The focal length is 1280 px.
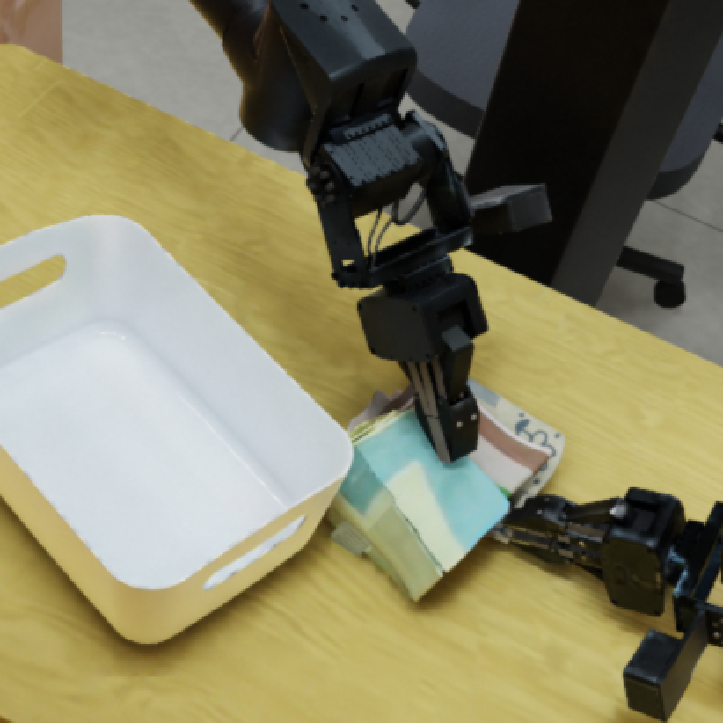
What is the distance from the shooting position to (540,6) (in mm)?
1242

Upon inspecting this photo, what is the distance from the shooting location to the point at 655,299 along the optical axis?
7.486 ft

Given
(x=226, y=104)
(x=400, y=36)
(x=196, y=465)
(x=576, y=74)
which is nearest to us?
(x=400, y=36)

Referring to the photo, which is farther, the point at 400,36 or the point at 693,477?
the point at 693,477

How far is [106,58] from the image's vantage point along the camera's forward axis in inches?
96.98

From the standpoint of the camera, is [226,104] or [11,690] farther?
[226,104]

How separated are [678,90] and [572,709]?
683 millimetres

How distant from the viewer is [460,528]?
3.059ft

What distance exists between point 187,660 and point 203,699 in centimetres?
3.2

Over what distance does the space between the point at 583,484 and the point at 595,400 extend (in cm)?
9.6

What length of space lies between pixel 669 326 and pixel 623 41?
1143mm

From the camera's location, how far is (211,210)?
3.953 feet

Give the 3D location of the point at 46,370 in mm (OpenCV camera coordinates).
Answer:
(-256, 7, 1053)

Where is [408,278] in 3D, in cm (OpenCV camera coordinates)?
(3.3, -5.7, 88.8)

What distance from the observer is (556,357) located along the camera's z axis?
3.805 feet

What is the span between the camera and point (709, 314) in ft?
7.561

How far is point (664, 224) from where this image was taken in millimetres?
2440
